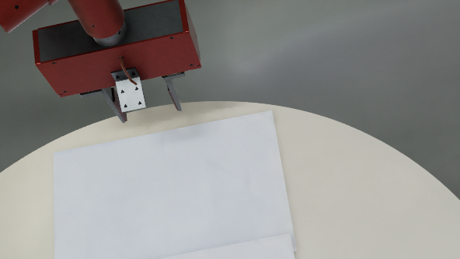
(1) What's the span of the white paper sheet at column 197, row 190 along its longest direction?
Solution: About 29.1 centimeters
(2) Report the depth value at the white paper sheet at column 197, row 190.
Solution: About 99.5 centimeters
